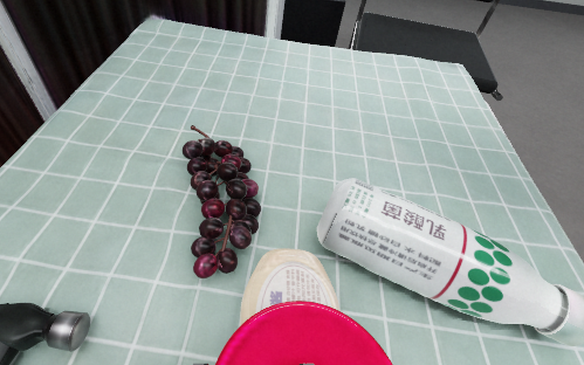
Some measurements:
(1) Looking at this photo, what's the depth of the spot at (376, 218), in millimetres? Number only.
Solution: 253
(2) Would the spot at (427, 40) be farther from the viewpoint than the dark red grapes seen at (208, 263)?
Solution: Yes
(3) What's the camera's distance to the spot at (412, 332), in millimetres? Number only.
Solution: 267
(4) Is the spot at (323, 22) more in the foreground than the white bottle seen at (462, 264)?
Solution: No
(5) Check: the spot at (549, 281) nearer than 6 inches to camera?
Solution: No
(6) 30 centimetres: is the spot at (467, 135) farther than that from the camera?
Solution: Yes
